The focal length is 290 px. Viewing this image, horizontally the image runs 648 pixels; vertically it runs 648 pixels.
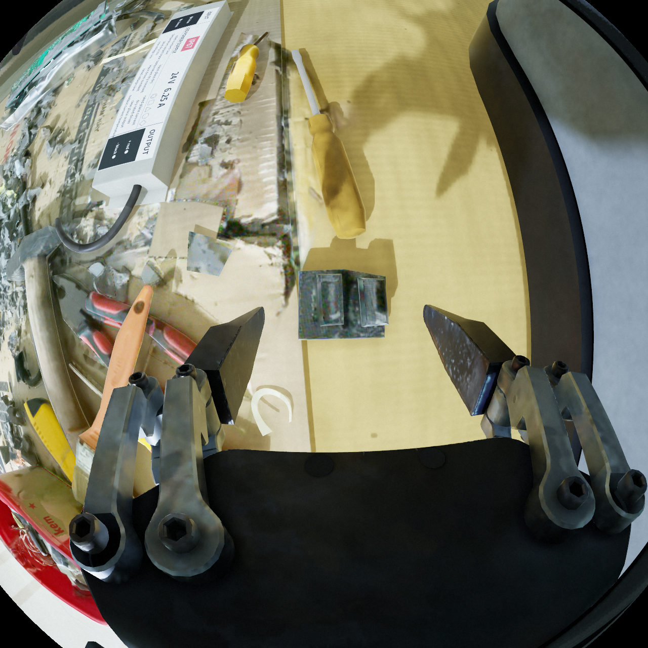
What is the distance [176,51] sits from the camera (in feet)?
0.487

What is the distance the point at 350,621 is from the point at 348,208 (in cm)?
17.1

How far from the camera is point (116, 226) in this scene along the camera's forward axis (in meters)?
0.164

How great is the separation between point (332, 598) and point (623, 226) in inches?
5.57

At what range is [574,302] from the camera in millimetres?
96

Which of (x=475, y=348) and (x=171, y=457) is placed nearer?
(x=171, y=457)

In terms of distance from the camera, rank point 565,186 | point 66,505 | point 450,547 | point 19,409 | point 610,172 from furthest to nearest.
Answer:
point 19,409
point 66,505
point 565,186
point 610,172
point 450,547

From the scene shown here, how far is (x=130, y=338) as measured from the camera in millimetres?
156

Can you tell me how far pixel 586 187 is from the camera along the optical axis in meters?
0.078

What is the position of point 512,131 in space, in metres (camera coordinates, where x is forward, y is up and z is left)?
(0.113, 0.111, -0.109)

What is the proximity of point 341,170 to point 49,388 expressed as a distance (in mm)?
279

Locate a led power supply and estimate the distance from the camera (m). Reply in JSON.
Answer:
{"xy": [151, 104], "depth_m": 0.150}

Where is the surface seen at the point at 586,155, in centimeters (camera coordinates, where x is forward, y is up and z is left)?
(7.1, 7.4, -11.5)

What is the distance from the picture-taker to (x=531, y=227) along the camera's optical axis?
0.121 m

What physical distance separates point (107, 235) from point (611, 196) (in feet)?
0.962

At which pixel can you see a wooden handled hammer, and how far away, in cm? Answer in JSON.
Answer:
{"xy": [48, 348], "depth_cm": 16.0}

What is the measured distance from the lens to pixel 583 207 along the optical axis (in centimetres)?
8.3

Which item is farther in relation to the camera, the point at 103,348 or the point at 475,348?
the point at 103,348

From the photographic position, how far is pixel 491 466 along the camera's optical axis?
4.0 centimetres
